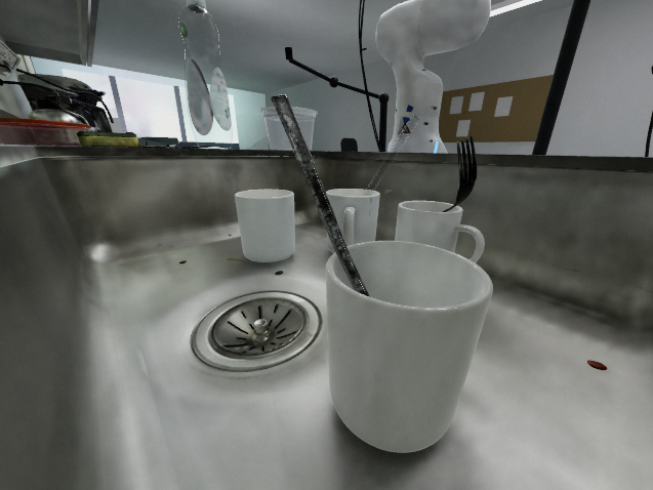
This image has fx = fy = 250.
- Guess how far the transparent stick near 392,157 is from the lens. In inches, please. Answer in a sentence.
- The transparent stick near 392,157 sits 11.7in from the camera.
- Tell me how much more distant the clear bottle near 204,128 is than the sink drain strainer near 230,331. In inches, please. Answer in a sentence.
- The range offset of the clear bottle near 204,128 beyond the sink drain strainer near 230,331 is 10.6in.
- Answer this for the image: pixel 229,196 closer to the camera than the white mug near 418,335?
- No
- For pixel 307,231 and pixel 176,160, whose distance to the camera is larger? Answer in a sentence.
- From the camera's viewpoint, the farther of pixel 307,231 and pixel 176,160 is pixel 307,231.
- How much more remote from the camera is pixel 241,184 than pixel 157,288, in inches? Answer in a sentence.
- Pixel 241,184 sits deeper in the scene than pixel 157,288, by 6.8in.
